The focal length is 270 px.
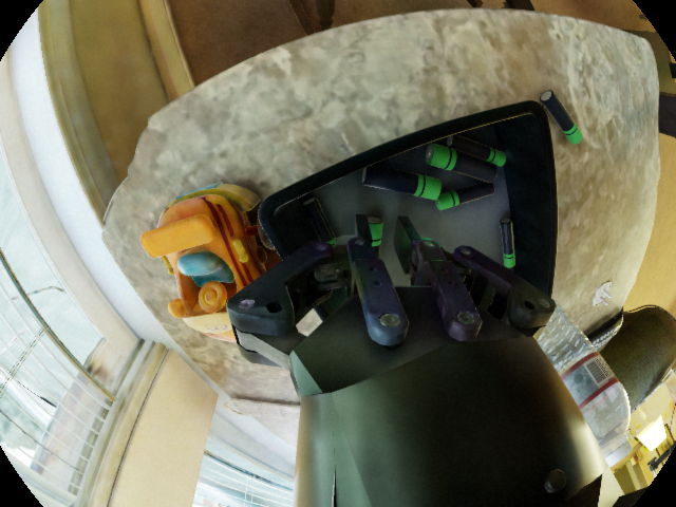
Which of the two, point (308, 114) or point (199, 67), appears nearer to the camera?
point (308, 114)

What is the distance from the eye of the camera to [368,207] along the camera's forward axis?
177 millimetres

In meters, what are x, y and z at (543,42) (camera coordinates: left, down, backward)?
(-0.156, -0.161, -0.115)

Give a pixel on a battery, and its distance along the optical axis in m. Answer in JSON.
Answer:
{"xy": [462, 195], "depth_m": 0.163}

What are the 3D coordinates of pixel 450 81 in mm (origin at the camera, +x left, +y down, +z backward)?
(-74, -113, -140)

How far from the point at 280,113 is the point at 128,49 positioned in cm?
55.9

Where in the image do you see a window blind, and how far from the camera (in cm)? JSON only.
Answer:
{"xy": [79, 365], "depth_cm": 17.7}

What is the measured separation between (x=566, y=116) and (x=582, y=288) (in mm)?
222

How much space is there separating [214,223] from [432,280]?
4.49 inches

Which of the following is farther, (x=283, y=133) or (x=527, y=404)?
(x=283, y=133)

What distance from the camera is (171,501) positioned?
0.615ft

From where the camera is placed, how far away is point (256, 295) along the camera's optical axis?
90mm

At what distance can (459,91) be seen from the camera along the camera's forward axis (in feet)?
0.469

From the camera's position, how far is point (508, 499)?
0.019 m

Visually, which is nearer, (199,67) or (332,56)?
(332,56)

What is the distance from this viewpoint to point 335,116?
0.504 feet

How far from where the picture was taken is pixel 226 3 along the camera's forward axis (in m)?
0.466

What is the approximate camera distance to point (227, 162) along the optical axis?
16.6 centimetres

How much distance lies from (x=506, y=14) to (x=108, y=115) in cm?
54.5
